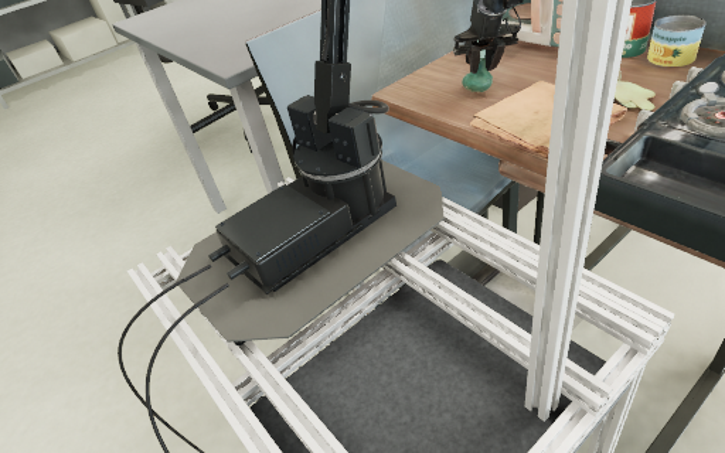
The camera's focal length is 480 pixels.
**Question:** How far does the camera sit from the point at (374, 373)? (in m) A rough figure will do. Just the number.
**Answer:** 0.47

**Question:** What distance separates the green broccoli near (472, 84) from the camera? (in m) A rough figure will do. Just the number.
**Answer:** 0.78

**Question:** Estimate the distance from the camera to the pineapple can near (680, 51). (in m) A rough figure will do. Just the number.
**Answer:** 0.74

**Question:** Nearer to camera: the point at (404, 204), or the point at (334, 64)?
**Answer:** point at (334, 64)

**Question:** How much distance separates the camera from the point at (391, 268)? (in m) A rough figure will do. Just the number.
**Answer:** 0.53

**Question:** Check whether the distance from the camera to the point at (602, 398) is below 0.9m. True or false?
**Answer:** true

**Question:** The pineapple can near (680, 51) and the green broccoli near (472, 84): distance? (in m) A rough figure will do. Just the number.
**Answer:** 0.32

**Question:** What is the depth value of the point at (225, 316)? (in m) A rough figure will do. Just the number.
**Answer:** 0.48

